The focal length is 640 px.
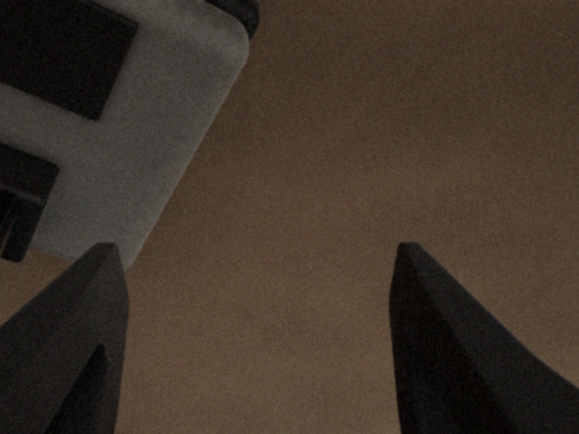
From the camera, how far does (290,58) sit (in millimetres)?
975

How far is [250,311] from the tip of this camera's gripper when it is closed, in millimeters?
1268

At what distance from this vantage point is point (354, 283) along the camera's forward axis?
4.273 ft

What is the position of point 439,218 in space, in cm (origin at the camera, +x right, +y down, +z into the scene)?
(27.9, 0.3, 119.5)

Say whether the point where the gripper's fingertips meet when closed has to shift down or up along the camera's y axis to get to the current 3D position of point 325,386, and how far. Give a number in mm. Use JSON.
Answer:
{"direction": "down", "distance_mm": 400}

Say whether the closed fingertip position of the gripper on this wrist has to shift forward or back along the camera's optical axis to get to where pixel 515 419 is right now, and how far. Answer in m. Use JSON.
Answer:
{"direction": "back", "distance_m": 0.044}

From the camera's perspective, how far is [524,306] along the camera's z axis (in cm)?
136.1

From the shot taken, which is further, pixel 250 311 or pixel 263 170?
pixel 250 311

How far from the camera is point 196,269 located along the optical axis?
4.147 feet

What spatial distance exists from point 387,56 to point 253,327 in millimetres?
671

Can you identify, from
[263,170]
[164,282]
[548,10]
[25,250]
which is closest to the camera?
[25,250]

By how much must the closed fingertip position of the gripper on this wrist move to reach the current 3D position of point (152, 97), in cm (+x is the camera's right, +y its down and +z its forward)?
(-16.8, -16.0, 70.0)

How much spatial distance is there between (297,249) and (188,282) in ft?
0.777

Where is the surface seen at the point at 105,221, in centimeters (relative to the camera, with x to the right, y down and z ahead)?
(-27.0, 0.7, 93.1)

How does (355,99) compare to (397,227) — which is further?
(397,227)

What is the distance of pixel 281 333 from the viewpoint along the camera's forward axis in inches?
55.08

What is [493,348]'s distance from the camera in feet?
0.216

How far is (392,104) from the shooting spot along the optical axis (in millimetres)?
1034

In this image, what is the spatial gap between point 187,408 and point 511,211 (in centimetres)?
91.1

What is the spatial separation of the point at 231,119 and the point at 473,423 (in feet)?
3.288

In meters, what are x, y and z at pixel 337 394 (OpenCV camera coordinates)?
(0.116, 0.432, 1.553)

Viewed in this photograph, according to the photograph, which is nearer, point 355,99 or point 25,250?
point 25,250

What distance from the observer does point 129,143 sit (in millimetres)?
844

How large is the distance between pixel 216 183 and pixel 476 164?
0.456 m

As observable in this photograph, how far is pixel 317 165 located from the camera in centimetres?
110.8

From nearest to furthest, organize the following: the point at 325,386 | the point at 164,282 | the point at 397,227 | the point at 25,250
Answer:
the point at 25,250 < the point at 397,227 < the point at 164,282 < the point at 325,386

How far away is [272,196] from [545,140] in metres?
0.478
